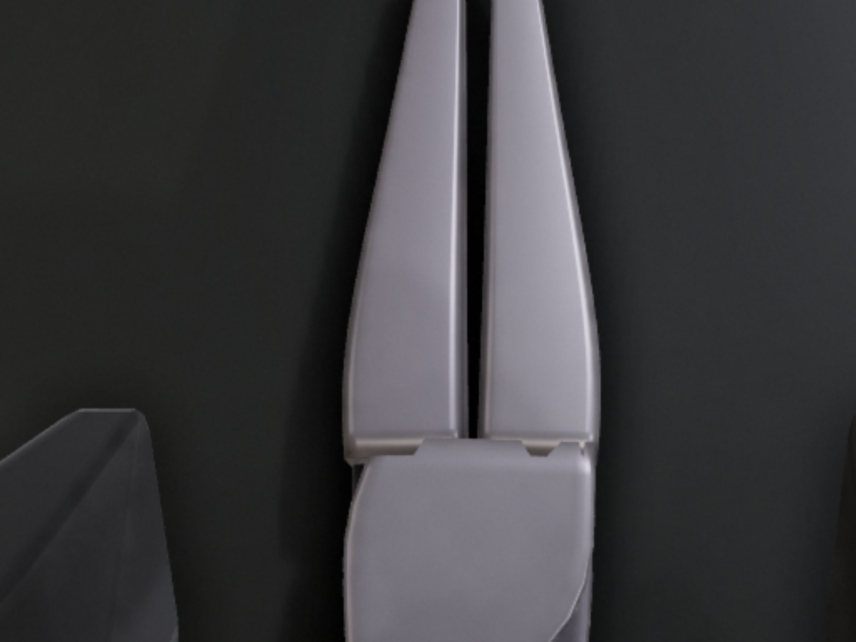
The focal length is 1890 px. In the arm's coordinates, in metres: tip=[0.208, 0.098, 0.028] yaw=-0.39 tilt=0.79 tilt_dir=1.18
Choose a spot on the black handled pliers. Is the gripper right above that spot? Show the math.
Black handled pliers: at (424, 566)
Spot straight below the gripper: (506, 546)
Error right in the image ≈ -0.004 m
Error up in the image ≈ -0.001 m
Image right, in the arm's axes = (cos(yaw), sin(yaw)) = (cos(-0.39), sin(-0.39)) = (0.925, -0.380)
Image up, in the arm's axes = (-sin(yaw), cos(yaw)) = (0.380, 0.925)
Move = error right * image right + error up * image up = -0.004 * (0.925, -0.380) + (-0.001) * (0.380, 0.925) = (-0.004, 0.001) m
Target = tip + move = (0.208, 0.098) + (-0.004, 0.001) = (0.204, 0.099) m
Distance to move = sqrt((-0.004)^2 + 0.001^2) = 0.004 m
Lined up (within 0.02 m)? 0.004 < 0.02, so yes
